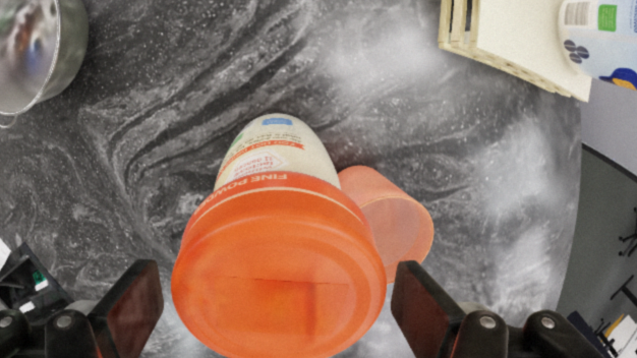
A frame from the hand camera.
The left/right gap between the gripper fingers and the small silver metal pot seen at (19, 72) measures 260 mm to the left.
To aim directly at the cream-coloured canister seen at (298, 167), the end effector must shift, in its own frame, up.
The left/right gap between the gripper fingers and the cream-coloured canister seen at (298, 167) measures 9 mm to the right.
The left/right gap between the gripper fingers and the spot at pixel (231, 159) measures 23 mm to the left.
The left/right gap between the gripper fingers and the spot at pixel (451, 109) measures 156 mm to the right.
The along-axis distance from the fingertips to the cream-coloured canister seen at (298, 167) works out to 20 mm.
